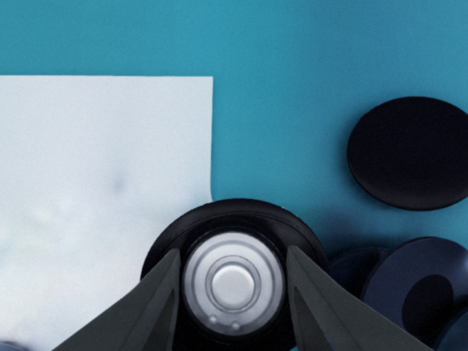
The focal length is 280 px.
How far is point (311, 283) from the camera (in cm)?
8.0
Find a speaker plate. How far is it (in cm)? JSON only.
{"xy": [430, 149], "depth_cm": 16.3}
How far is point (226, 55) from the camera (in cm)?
18.9
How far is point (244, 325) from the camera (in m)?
0.11
